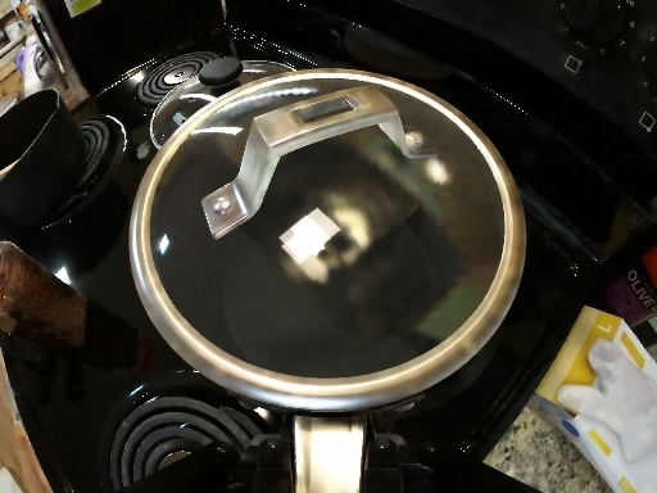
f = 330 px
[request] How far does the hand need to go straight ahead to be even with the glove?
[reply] ~50 mm
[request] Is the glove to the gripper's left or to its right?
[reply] right
